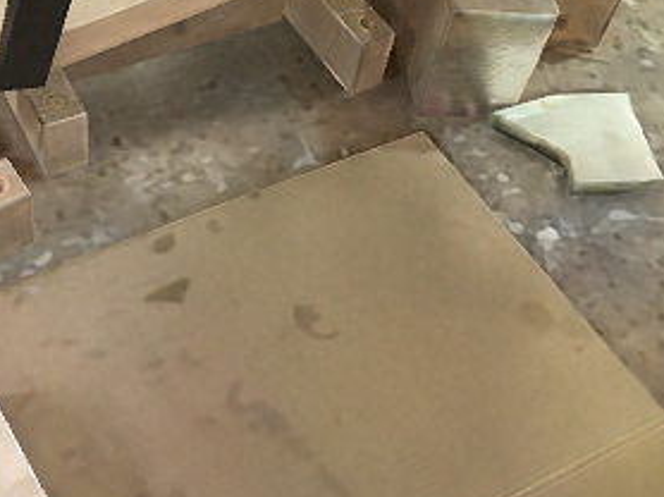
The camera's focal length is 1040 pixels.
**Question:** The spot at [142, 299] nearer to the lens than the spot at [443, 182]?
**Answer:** yes

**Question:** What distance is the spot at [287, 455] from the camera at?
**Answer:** Looks like 0.439 metres.

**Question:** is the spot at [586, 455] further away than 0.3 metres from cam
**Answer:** yes

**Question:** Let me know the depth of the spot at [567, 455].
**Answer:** The depth is 0.463 metres.

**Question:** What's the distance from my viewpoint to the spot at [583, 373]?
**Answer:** Somewhere near 0.490 metres.

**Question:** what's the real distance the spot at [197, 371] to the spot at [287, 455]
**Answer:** Estimated: 0.054 metres.

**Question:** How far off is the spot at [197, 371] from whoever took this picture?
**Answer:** I'd estimate 0.455 metres.

